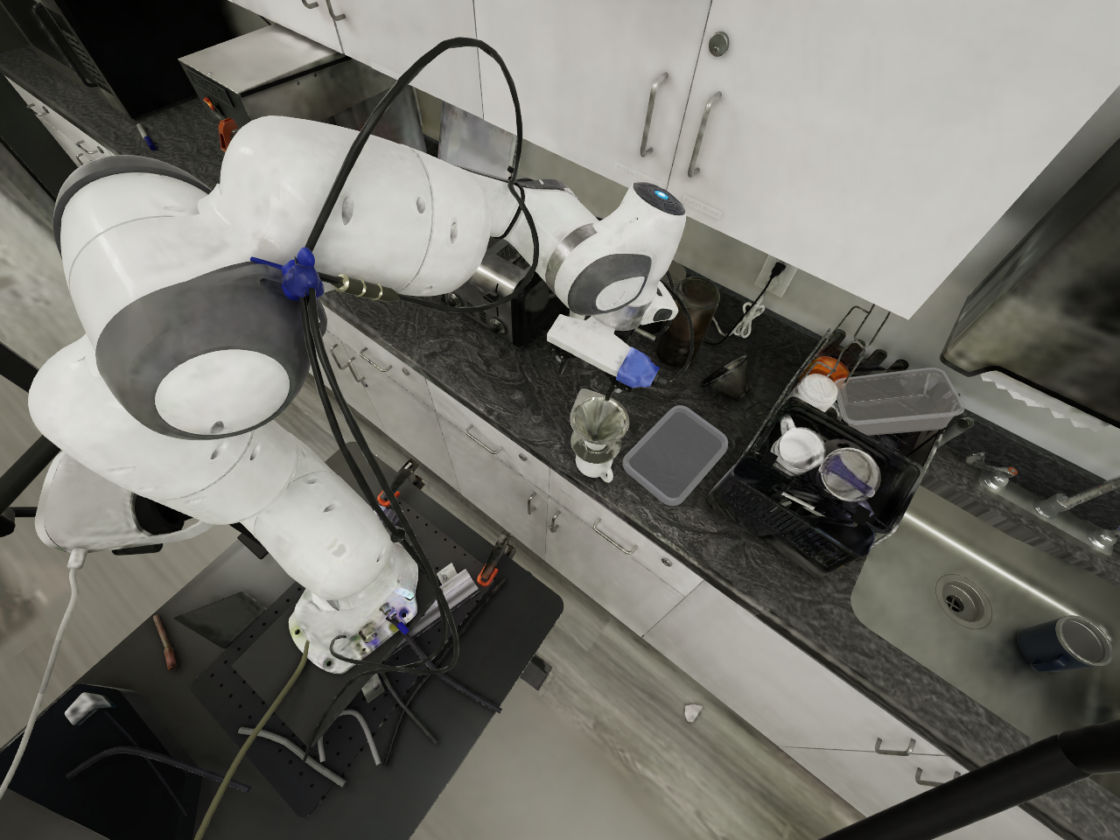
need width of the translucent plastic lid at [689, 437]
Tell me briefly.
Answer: Best guess: 15.1 cm.
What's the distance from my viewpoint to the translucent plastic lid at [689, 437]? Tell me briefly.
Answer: 109.1 cm, roughly.
